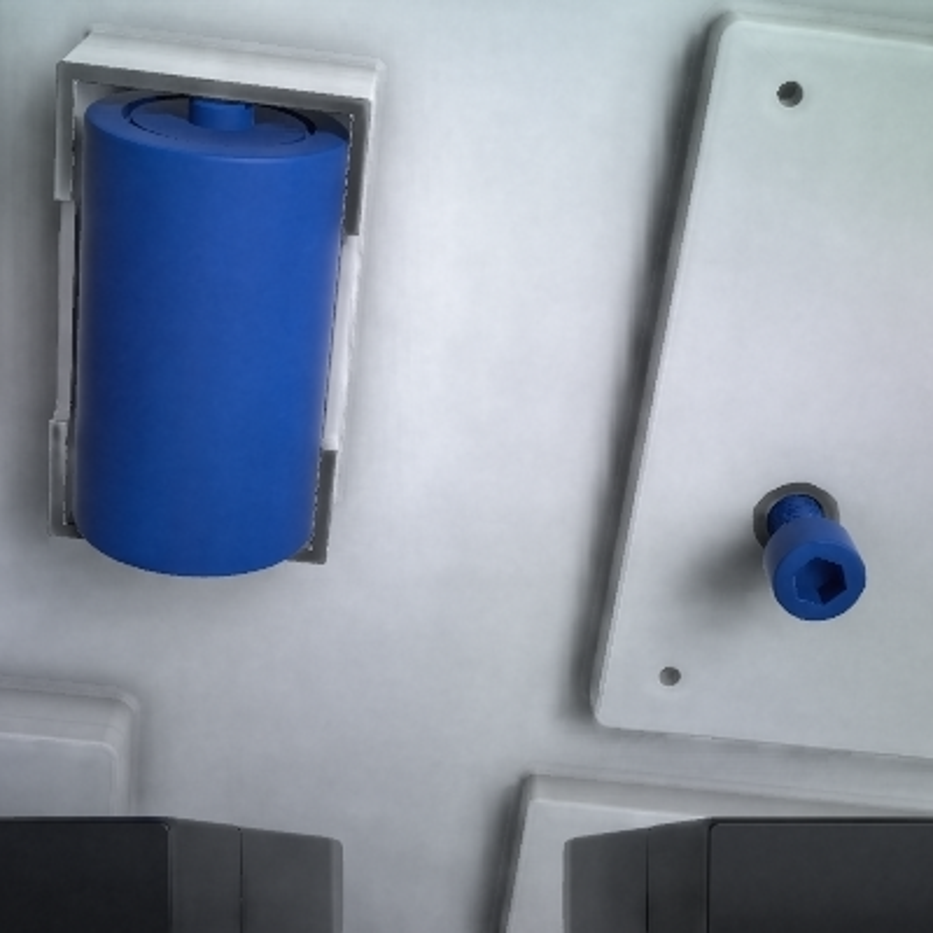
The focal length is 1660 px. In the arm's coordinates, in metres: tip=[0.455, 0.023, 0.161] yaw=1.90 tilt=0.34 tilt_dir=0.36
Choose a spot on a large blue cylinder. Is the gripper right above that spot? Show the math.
Large blue cylinder: at (166, 276)
Spot straight below the gripper: (454, 596)
Error right in the picture ≈ -0.034 m
Error up in the picture ≈ 0.064 m
Picture right, in the arm's axes = (cos(yaw), sin(yaw)) = (cos(1.90), sin(1.90)) = (-0.323, 0.946)
Picture up, in the arm's axes = (-sin(yaw), cos(yaw)) = (-0.946, -0.323)
Move = error right × picture right + error up × picture up = -0.034 × (-0.323, 0.946) + 0.064 × (-0.946, -0.323) = (-0.050, -0.053) m
Goal = tip + move = (0.455, 0.023) + (-0.050, -0.053) = (0.405, -0.030) m
Distance to move = √((-0.050)² + (-0.053)²) = 0.073 m
Lined up (within 0.02 m)? 0.073 ≥ 0.02, so no
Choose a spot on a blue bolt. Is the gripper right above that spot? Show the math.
Blue bolt: at (803, 542)
Spot straight below the gripper: (454, 596)
Error right in the picture ≈ 0.048 m
Error up in the picture ≈ 0.024 m
Picture right, in the arm's axes = (cos(yaw), sin(yaw)) = (cos(1.90), sin(1.90)) = (-0.323, 0.946)
Picture up, in the arm's axes = (-sin(yaw), cos(yaw)) = (-0.946, -0.323)
Move = error right × picture right + error up × picture up = 0.048 × (-0.323, 0.946) + 0.024 × (-0.946, -0.323) = (-0.038, 0.038) m
Goal = tip + move = (0.455, 0.023) + (-0.038, 0.038) = (0.417, 0.061) m
Distance to move = √((-0.038)² + 0.038²) = 0.054 m
Lined up (within 0.02 m)? 0.054 ≥ 0.02, so no
